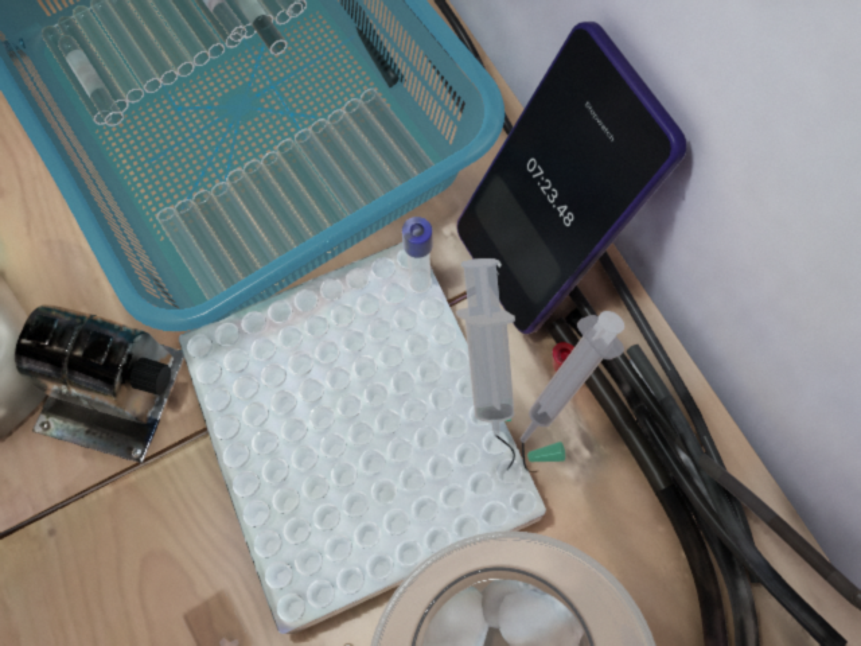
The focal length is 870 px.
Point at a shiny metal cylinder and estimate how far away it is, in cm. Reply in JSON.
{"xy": [100, 373], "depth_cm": 44.2}
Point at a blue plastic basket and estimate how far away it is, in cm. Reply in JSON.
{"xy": [26, 24], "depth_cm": 57.4}
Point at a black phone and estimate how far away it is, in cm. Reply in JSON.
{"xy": [557, 222], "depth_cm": 43.9}
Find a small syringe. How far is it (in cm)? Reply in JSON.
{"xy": [602, 327], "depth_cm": 35.2}
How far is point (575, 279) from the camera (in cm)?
44.2
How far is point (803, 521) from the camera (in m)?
0.462
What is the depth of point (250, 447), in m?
0.462
